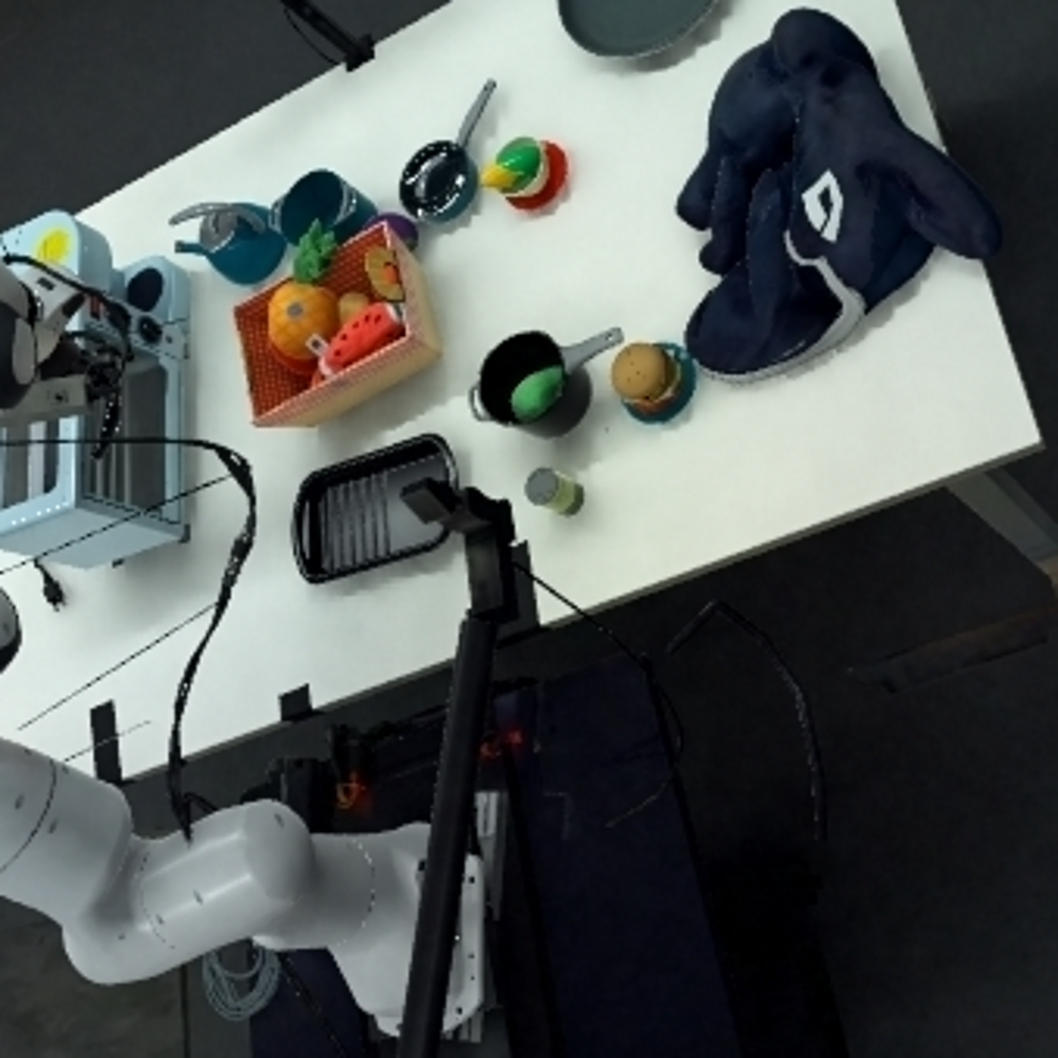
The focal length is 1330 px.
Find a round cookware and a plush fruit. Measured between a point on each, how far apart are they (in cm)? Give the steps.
Round cookware: at (435, 188), depth ≈ 175.5 cm
Plush fruit: at (298, 316), depth ≈ 164.8 cm
Offset across the image ≈ 23.2 cm
Depth offset = 175.5 − 164.8 = 10.7 cm
Total distance = √(offset across the image² + depth offset²) = √(23.2² + 10.7²) = 25.5 cm
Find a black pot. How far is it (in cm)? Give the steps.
Pixel: (575, 376)
Edge pixels: (495, 346), (592, 397)
Span in pixels = √((592 − 495)² + (397 − 346)²) = 110 px
Actual span ≈ 12.9 cm
Distance = focal length × actual span / span in pixels = 1330 × 12.9 / 110 = 156.0 cm
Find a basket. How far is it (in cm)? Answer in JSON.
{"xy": [319, 404], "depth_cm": 170.4}
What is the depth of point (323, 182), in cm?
181.5
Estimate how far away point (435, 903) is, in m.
1.033
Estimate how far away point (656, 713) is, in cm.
149.8
